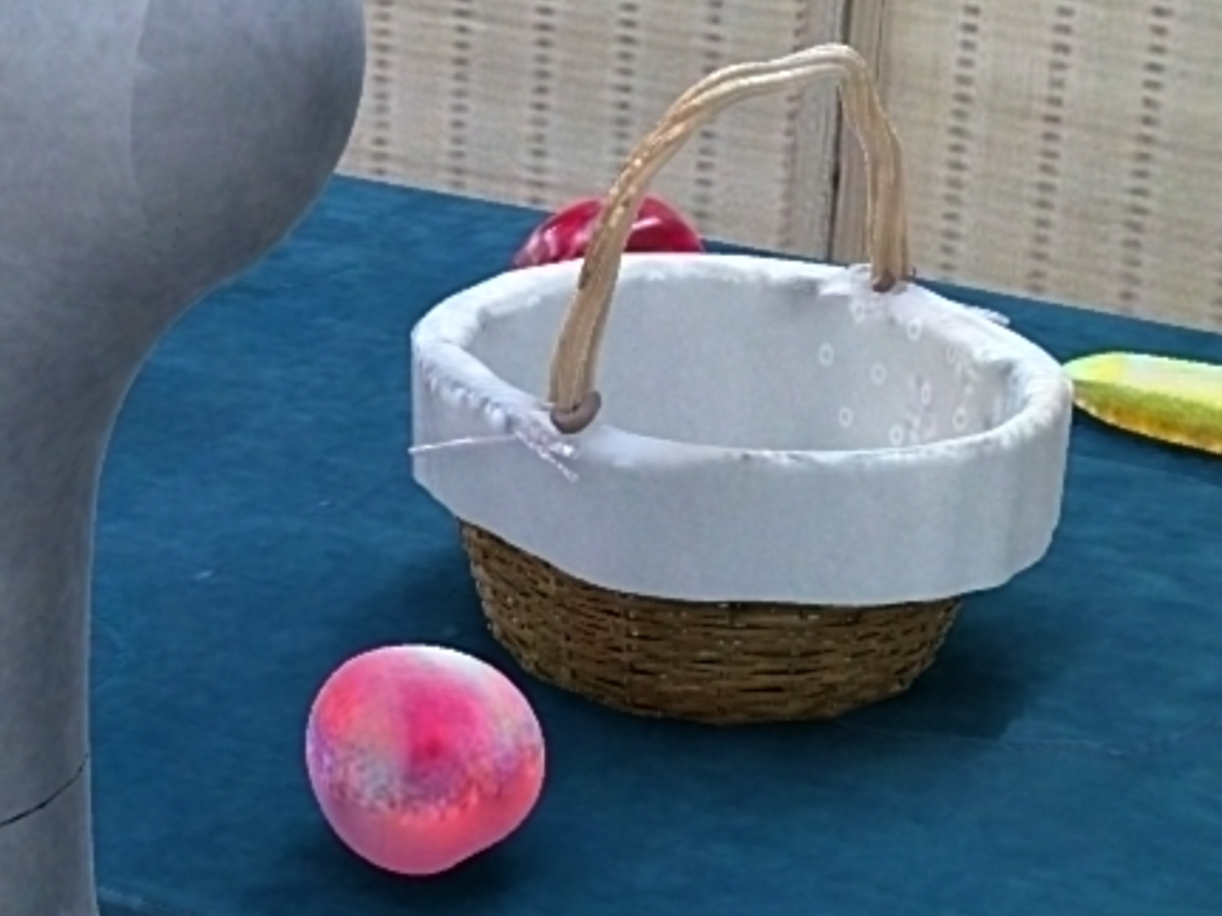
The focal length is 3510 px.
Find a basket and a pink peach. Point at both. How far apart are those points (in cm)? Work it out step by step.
Basket: at (633, 452), depth ≈ 118.7 cm
Pink peach: at (472, 752), depth ≈ 111.1 cm
Difference in the image plane ≈ 11.5 cm
Depth difference = 118.7 - 111.1 = 7.6 cm
Total distance = √(difference in the image plane² + depth difference²) = √(11.5² + 7.6²) = 13.8 cm
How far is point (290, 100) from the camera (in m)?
0.741
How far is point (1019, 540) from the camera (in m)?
1.216
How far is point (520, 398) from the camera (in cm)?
122.9
